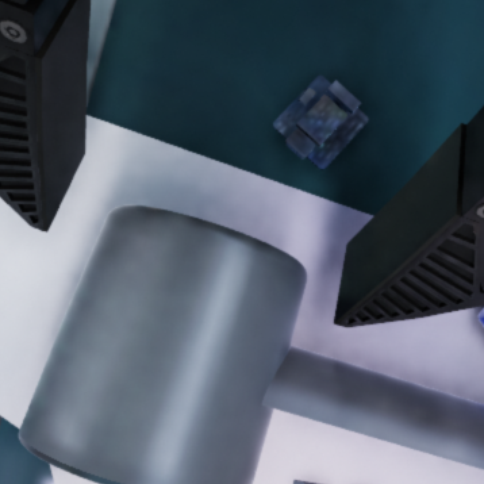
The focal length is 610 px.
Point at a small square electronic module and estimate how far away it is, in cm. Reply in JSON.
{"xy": [317, 106], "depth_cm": 21.1}
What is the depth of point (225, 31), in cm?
21.6
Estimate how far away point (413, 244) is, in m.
0.137
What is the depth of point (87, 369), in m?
0.138
